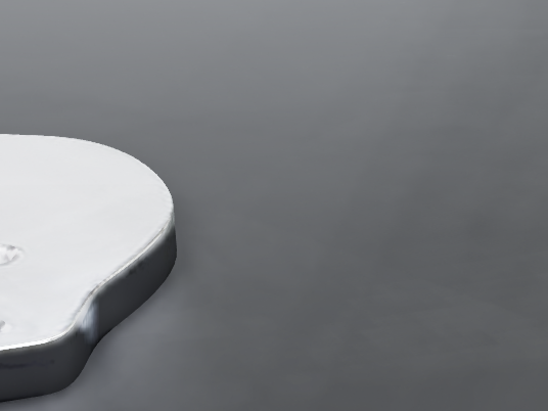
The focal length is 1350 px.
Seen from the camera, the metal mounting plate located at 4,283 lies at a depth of 441 millimetres.
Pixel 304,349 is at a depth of 436 millimetres.
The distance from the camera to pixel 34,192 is 501 millimetres.
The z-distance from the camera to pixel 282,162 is 565 millimetres.
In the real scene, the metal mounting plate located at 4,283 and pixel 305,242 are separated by 116 millimetres, point to point.
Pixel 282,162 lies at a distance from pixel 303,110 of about 56 millimetres.
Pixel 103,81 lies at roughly 656 millimetres from the camera.
